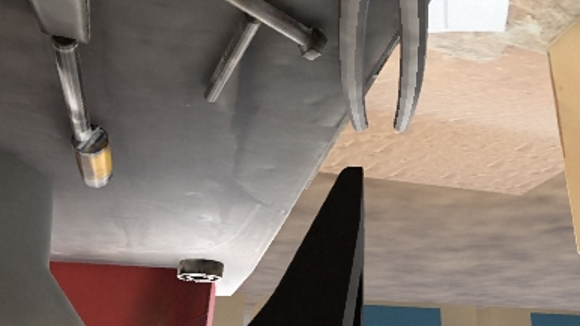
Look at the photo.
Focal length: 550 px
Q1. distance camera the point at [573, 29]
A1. The point at [573, 29] sits about 137 cm away.

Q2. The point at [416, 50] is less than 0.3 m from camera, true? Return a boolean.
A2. True

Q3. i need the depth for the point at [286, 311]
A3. Depth: 6 cm.

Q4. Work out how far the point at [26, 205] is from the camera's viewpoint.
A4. Estimated at 32 cm.

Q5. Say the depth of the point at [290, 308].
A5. Around 6 cm.

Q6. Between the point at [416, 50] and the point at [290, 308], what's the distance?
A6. Just about 14 cm.

